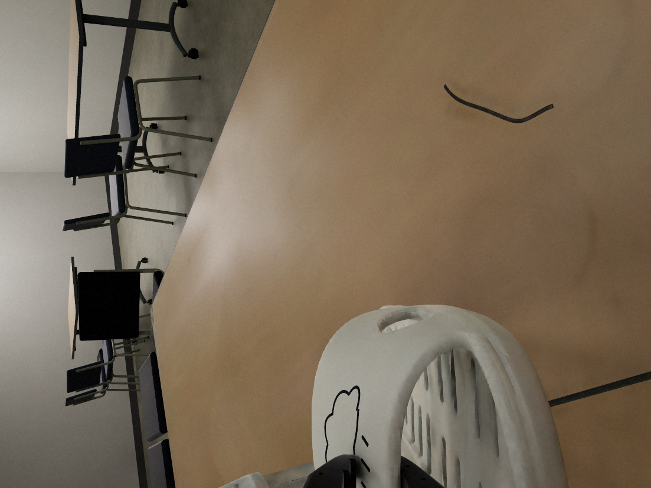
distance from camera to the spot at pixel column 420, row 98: 44.9 centimetres
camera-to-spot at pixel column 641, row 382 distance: 30.0 centimetres
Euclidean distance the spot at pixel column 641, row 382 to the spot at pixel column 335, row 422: 18.6 centimetres
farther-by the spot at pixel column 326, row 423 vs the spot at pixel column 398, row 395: 4.4 centimetres
